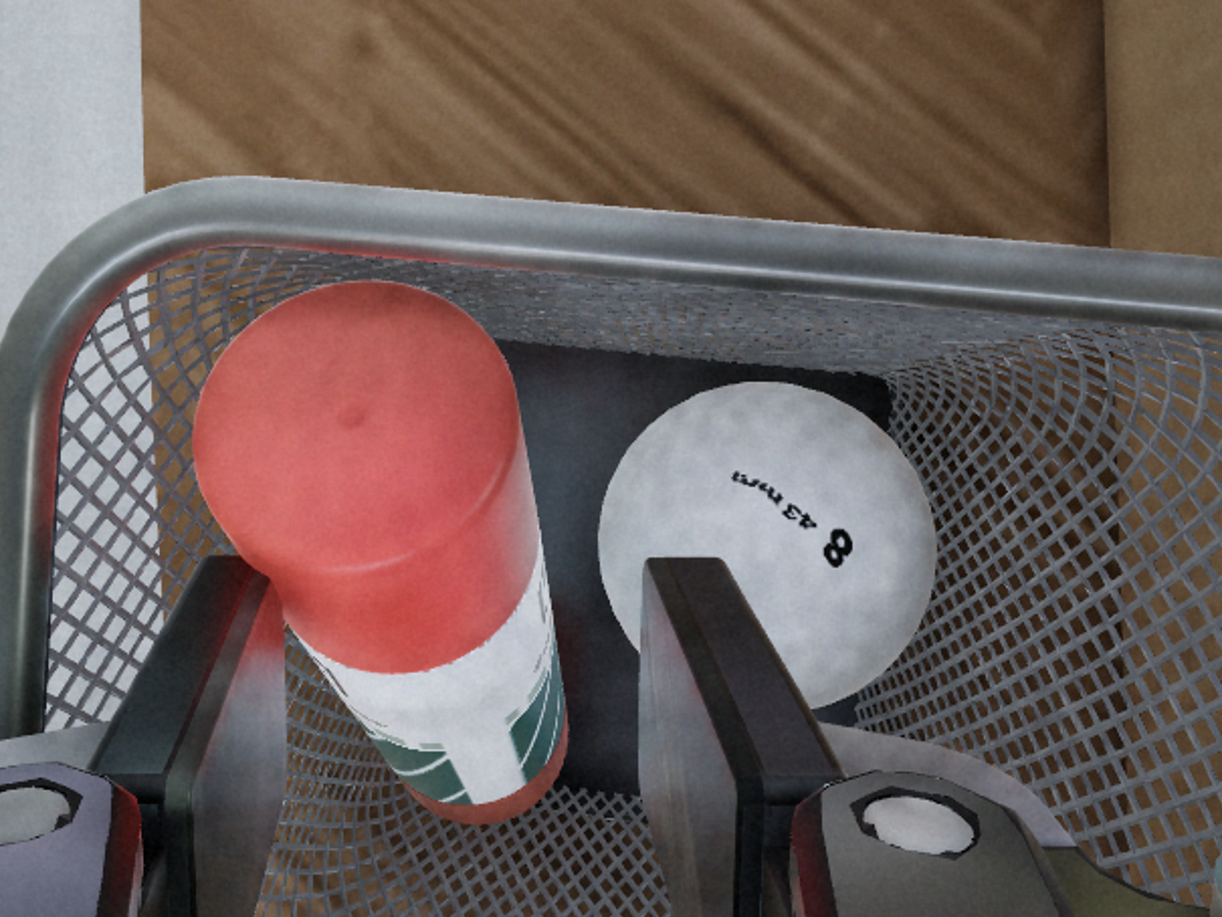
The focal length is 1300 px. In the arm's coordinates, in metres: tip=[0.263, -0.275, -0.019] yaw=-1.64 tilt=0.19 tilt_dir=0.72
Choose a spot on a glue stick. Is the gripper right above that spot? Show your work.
Glue stick: pixel (451, 738)
Spot straight below the gripper: (473, 648)
Error right in the image ≈ -0.005 m
Error up in the image ≈ -0.015 m
Image right, in the arm's axes = (cos(yaw), sin(yaw)) = (cos(-1.64), sin(-1.64)) = (-0.069, -0.998)
Image up, in the arm's axes = (-sin(yaw), cos(yaw)) = (0.998, -0.069)
Move = error right × image right + error up × image up = -0.005 × (-0.069, -0.998) + (-0.015) × (0.998, -0.069) = (-0.015, 0.006) m
Target = tip + move = (0.263, -0.275) + (-0.015, 0.006) = (0.248, -0.269) m
Distance to move = √((-0.015)² + 0.006²) = 0.016 m
Lined up (within 0.02 m)? 0.016 < 0.02, so yes
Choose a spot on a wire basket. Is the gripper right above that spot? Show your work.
Wire basket: pixel (582, 368)
Spot straight below the gripper: (473, 648)
Error right in the image ≈ 0.007 m
Error up in the image ≈ 0.020 m
Image right, in the arm's axes = (cos(yaw), sin(yaw)) = (cos(-1.64), sin(-1.64)) = (-0.069, -0.998)
Image up, in the arm's axes = (-sin(yaw), cos(yaw)) = (0.998, -0.069)
Move = error right × image right + error up × image up = 0.007 × (-0.069, -0.998) + 0.020 × (0.998, -0.069) = (0.019, -0.008) m
Target = tip + move = (0.263, -0.275) + (0.019, -0.008) = (0.282, -0.283) m
Distance to move = √(0.019² + (-0.008)²) = 0.021 m
Lined up (within 0.02 m)? 0.021 ≥ 0.02, so no
